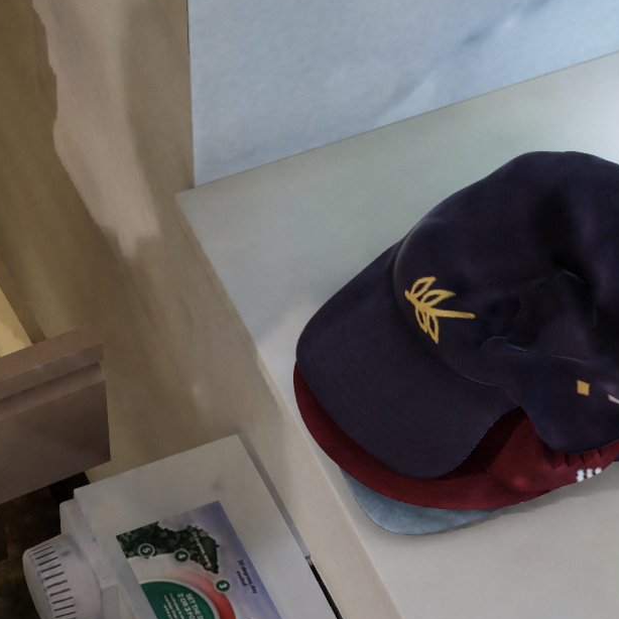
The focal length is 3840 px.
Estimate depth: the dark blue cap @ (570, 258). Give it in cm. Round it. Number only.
236
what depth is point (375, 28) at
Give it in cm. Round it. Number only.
255
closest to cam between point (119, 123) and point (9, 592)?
point (119, 123)
